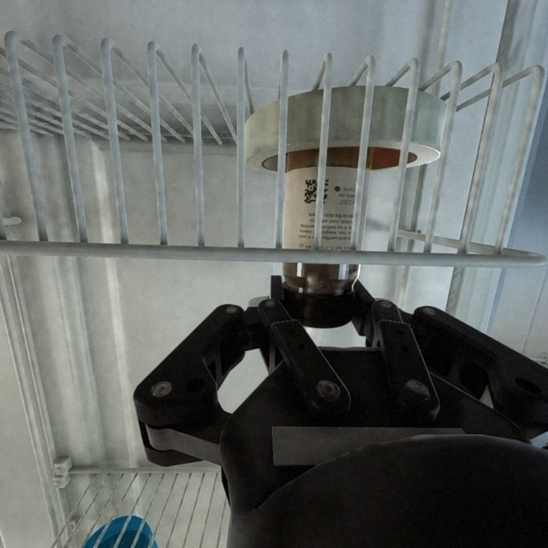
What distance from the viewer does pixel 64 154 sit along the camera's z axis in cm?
19.3

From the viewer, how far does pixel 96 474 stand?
0.246 m

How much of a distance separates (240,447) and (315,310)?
0.082m

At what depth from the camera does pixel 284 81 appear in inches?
2.93

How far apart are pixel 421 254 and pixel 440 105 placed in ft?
0.207

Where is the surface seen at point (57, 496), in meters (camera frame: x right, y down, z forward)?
(-0.221, 0.228, 0.256)

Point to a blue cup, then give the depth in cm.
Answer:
[110,533], 20.5 cm

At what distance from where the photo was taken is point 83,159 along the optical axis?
194 millimetres

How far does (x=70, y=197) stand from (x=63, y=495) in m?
0.291

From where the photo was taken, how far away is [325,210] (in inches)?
4.82

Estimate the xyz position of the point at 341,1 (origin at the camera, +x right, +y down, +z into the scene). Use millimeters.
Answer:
(45, -183, 169)

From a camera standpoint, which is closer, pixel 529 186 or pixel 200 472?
pixel 200 472

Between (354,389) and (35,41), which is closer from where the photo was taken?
(354,389)

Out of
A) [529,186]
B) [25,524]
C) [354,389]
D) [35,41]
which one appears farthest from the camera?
[529,186]

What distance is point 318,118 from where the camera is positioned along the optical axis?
9.4 centimetres

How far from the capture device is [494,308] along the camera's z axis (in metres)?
0.282

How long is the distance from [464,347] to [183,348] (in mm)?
110

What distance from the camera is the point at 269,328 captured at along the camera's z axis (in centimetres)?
10.5
